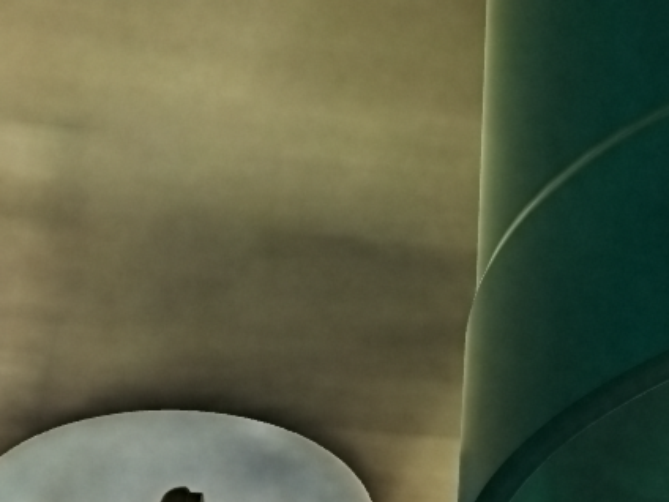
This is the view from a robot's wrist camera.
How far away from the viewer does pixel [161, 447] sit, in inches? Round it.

11 inches

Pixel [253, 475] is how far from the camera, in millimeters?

284 millimeters

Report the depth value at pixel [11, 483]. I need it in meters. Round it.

0.29 meters

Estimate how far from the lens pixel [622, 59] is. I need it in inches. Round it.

6 inches

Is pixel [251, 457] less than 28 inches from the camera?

Yes

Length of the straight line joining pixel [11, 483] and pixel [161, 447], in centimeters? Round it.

2 centimeters

